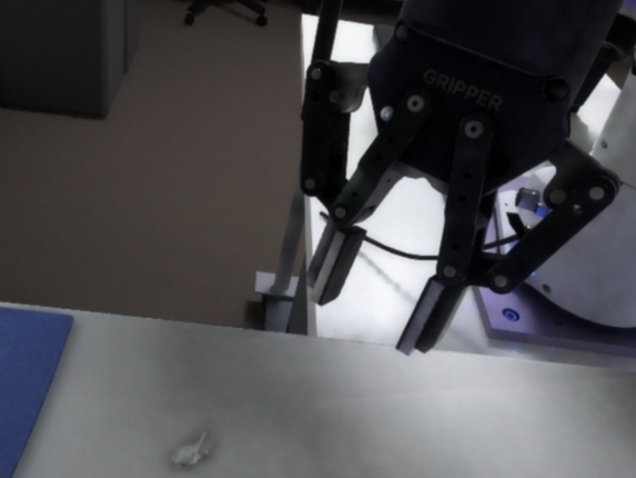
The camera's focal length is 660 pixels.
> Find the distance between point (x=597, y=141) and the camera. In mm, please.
648 millimeters
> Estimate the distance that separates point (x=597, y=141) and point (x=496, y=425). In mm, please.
361 millimeters
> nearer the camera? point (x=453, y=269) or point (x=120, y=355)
point (x=453, y=269)
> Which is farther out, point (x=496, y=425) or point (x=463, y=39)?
point (x=496, y=425)
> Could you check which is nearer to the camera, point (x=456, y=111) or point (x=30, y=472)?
point (x=456, y=111)
